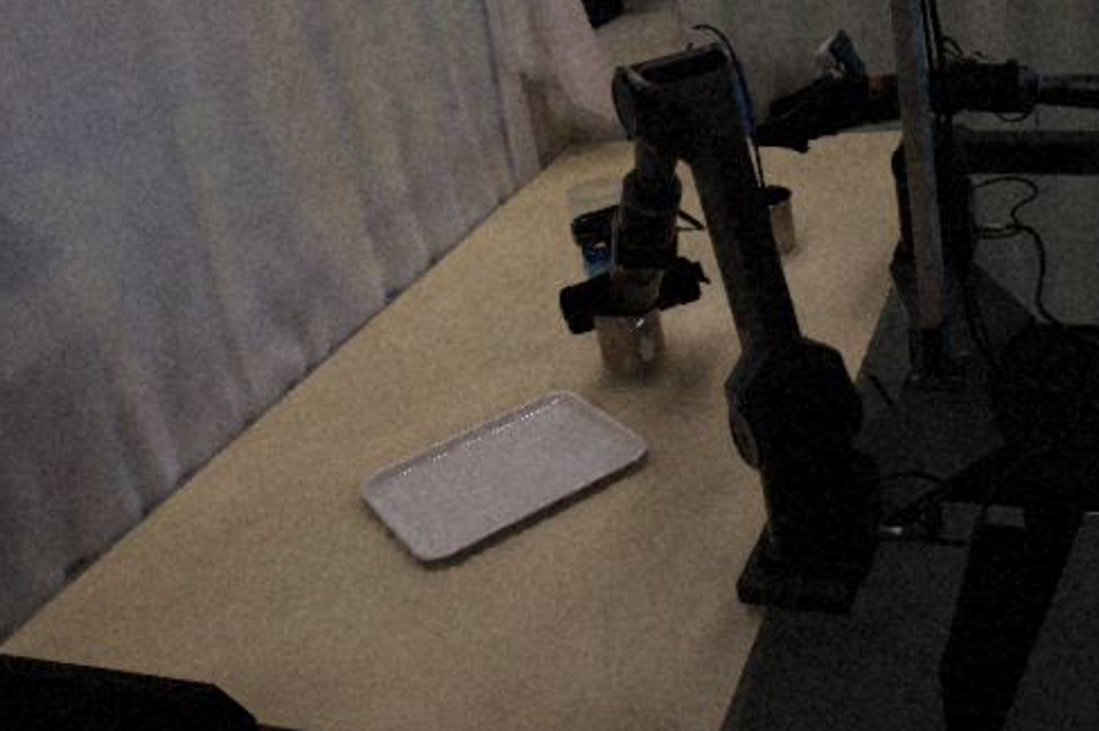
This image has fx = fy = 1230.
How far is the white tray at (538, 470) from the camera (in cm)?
129.5
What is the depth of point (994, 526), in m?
1.486
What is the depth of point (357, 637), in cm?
107.5
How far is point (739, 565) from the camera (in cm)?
109.0
